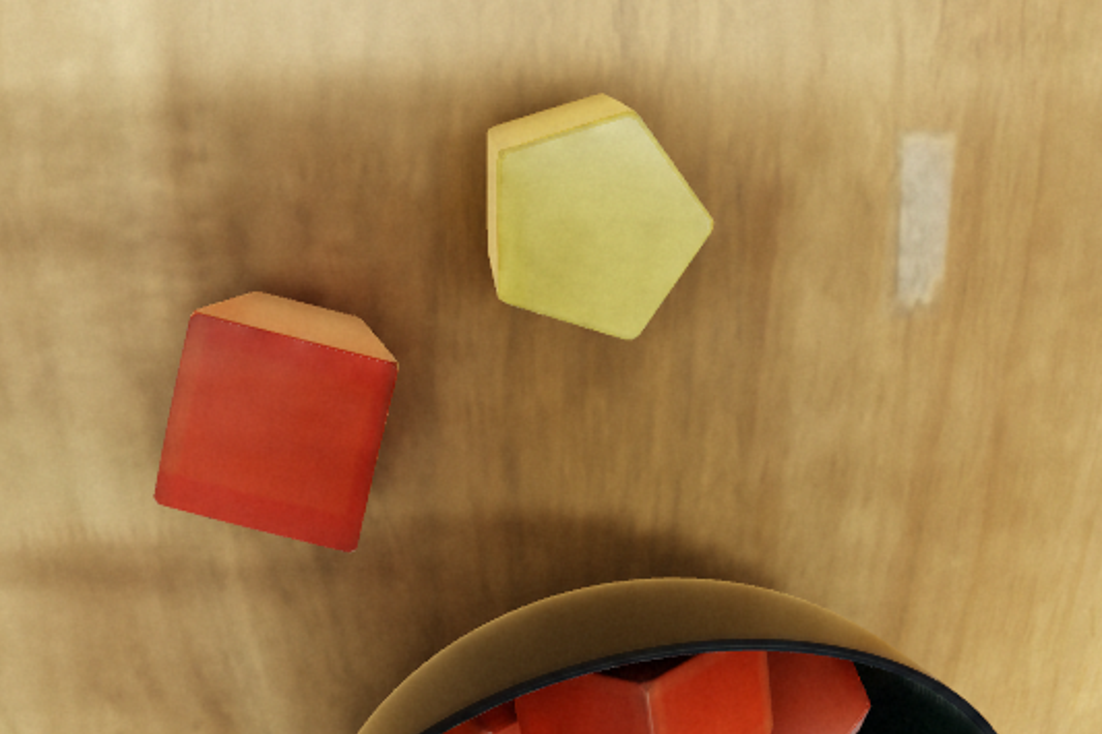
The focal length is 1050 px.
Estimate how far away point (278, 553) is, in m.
0.226
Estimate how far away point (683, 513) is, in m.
0.247
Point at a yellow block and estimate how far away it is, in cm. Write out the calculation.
Location: (563, 226)
Edges: (488, 216), (711, 216)
Size in pixels = 711 − 488 = 223 px
Actual size ≈ 3.9 cm
Distance = focal length × actual size / size in pixels = 1050 × 3.9 / 223 = 18.4 cm
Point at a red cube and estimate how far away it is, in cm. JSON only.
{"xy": [267, 393], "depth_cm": 18.3}
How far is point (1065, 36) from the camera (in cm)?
22.9
